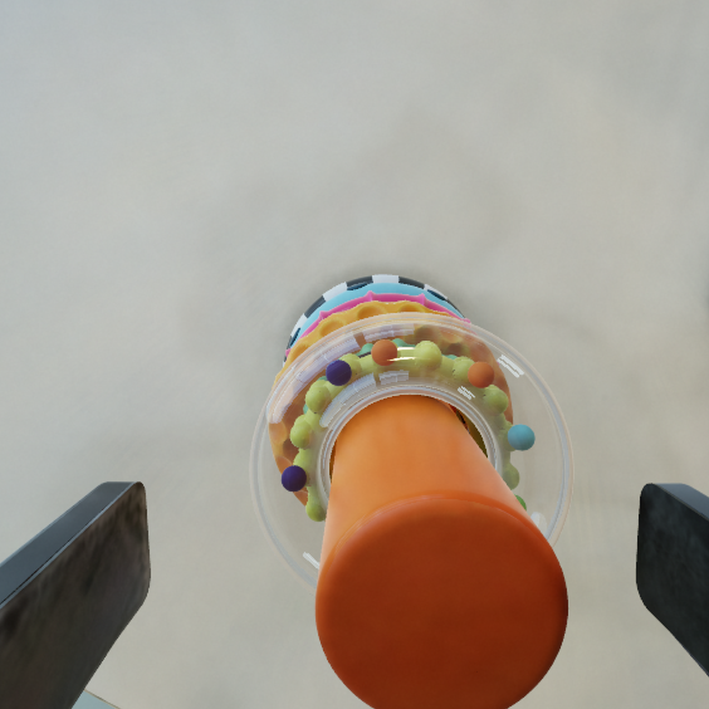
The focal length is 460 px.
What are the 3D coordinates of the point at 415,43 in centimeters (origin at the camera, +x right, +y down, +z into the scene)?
(3.2, -16.1, 23.2)

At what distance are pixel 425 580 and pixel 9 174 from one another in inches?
11.53

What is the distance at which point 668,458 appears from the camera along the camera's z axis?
269 millimetres

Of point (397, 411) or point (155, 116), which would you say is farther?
point (155, 116)

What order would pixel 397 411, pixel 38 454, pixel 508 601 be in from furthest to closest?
pixel 38 454
pixel 397 411
pixel 508 601

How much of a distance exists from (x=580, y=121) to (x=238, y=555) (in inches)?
12.21

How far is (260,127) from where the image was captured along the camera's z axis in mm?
240

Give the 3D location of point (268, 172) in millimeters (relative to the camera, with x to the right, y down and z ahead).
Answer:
(-46, -97, 244)

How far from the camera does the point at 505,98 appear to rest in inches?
9.31

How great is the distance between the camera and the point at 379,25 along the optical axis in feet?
0.758

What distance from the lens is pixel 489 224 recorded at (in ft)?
0.812

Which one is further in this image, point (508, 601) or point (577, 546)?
point (577, 546)

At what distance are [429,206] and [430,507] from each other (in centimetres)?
20.7

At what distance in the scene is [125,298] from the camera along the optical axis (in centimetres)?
25.6

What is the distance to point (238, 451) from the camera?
27.0cm

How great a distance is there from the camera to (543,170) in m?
0.242

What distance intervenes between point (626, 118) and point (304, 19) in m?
0.175

